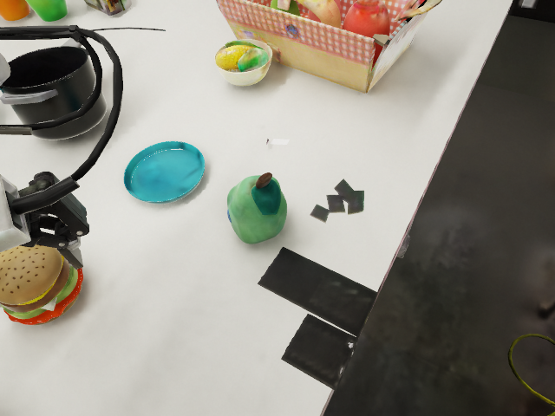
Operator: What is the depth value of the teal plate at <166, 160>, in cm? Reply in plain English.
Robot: In camera coordinates, the teal plate at <166, 160> has a depth of 52.0cm.
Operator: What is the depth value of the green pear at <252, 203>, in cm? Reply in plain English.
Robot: In camera coordinates, the green pear at <252, 203> has a depth of 38.5cm.
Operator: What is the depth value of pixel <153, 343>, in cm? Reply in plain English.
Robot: In camera coordinates, pixel <153, 343> has a depth of 38.2cm.
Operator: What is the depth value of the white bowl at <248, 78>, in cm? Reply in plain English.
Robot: In camera coordinates, the white bowl at <248, 78> has a depth of 57.4cm.
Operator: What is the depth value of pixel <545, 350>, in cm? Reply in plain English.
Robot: In camera coordinates, pixel <545, 350> has a depth of 108.6cm.
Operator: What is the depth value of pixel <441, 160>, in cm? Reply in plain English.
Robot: In camera coordinates, pixel <441, 160> has a depth of 150.7cm.
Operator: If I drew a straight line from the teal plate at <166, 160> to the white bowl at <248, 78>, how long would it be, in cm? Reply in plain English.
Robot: Straight-line distance, the teal plate at <166, 160> to the white bowl at <248, 78>: 16.5cm.
